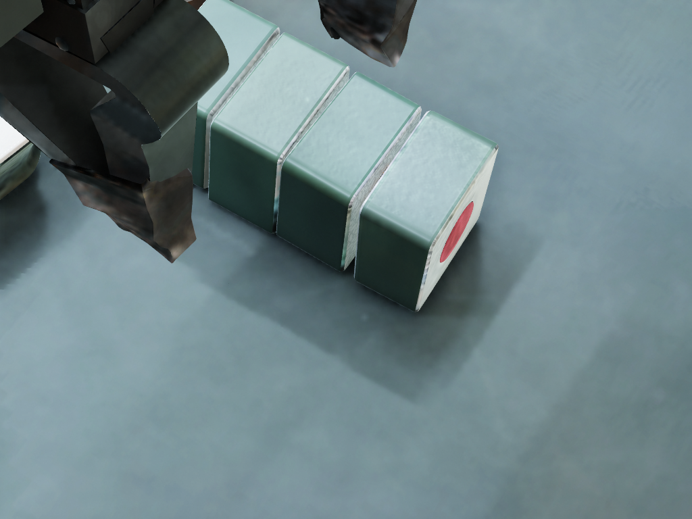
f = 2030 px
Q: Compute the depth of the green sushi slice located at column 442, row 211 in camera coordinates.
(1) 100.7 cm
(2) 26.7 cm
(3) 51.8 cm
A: (3)
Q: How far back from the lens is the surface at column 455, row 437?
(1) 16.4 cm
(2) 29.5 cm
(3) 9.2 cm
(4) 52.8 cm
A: (4)
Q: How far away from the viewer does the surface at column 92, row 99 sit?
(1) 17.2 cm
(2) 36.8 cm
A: (2)
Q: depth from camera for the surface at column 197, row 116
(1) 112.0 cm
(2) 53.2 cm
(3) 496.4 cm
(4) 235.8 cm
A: (2)
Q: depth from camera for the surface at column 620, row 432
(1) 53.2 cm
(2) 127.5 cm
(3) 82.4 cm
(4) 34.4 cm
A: (1)
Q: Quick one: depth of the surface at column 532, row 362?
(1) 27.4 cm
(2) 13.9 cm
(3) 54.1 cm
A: (3)
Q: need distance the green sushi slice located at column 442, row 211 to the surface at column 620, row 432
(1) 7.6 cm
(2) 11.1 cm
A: (1)
